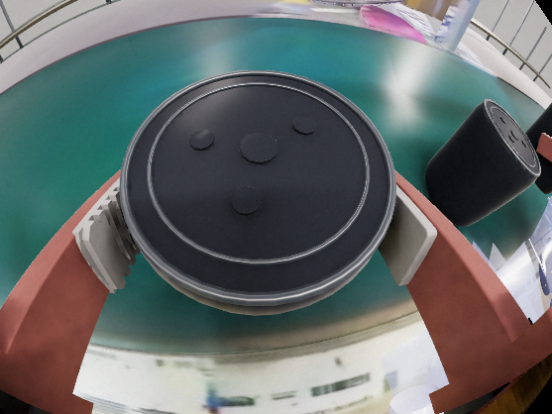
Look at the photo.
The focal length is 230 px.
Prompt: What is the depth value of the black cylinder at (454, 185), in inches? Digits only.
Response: 5.2

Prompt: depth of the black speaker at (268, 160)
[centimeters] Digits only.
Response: 4.9

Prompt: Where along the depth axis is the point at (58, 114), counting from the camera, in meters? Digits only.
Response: 0.176

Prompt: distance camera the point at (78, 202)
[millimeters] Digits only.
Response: 135

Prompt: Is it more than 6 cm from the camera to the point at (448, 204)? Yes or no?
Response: Yes.

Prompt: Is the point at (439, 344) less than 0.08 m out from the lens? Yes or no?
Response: Yes.

